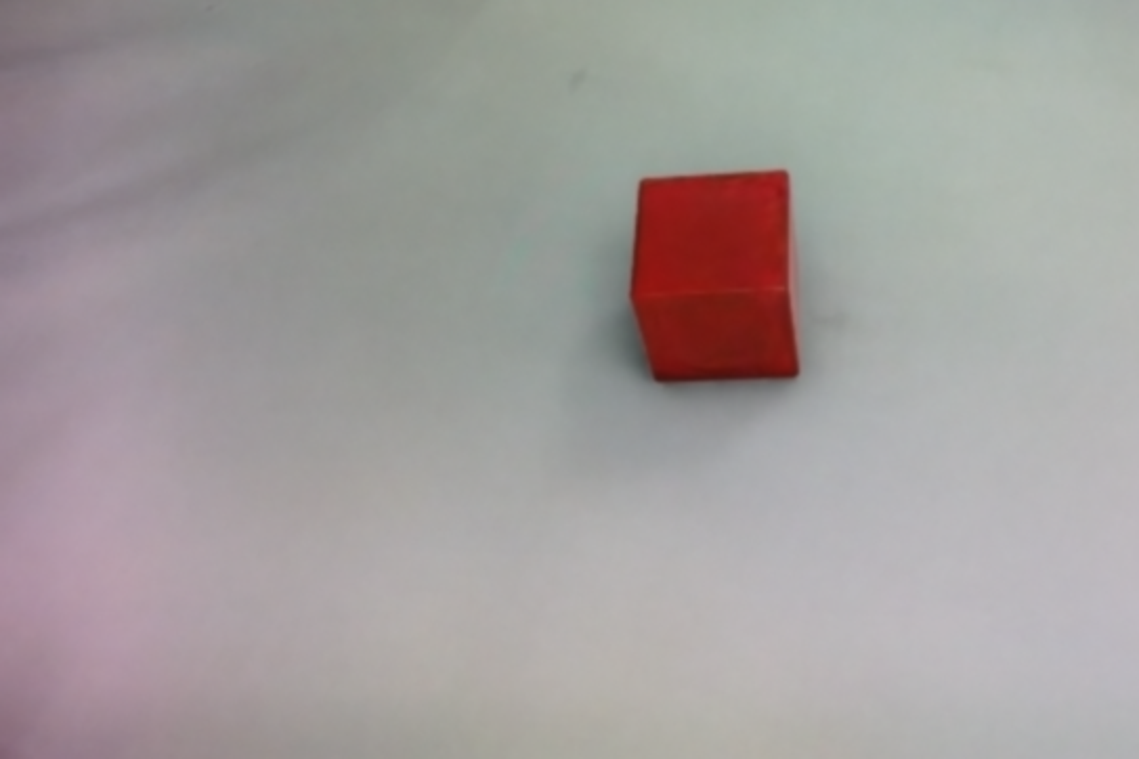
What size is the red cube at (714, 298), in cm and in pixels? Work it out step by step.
Real size ≈ 6.8 cm
Opposite edges: (710, 174), (718, 379)
Apparent size = √((718 - 710)² + (379 - 174)²) = 205 px
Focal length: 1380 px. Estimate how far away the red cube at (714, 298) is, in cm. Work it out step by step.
Distance from the camera = focal length · real size / apparent size = 1380 · 6.8 / 205 = 45.8 cm
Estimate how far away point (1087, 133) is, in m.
0.501
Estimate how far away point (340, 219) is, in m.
0.529
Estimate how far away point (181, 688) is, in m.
0.426
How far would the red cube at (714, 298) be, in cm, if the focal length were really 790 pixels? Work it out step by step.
Distance from the camera = focal length · real size / apparent size = 790 · 6.8 / 205 = 26.2 cm
